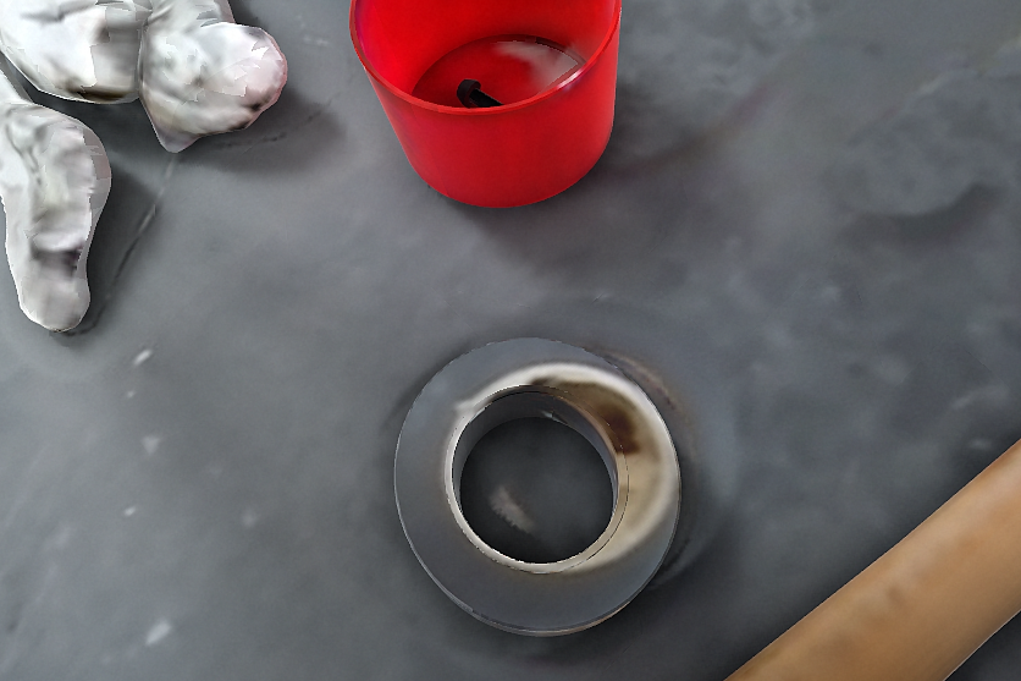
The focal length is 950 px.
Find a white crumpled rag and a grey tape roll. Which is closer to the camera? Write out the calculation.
White crumpled rag: at (191, 45), depth ~ 22.7 cm
Grey tape roll: at (437, 428), depth ~ 19.7 cm
Comparison: 19.7 < 22.7
Closer to the camera: grey tape roll
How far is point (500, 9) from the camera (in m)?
0.24
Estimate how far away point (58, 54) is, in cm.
22.8
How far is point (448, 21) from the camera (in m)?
0.24
